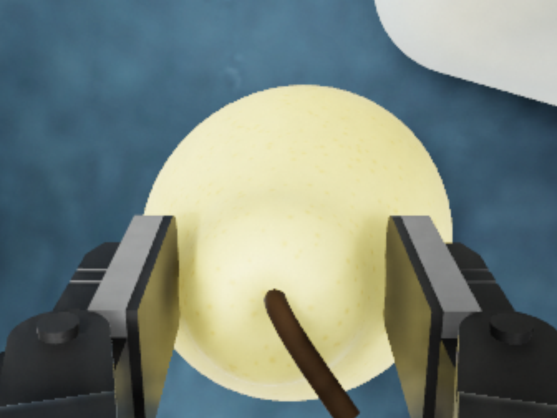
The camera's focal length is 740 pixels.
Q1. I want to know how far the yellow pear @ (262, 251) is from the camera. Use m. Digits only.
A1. 0.117

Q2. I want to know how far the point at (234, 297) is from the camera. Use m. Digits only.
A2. 0.118

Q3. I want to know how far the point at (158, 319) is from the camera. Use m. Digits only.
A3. 0.113

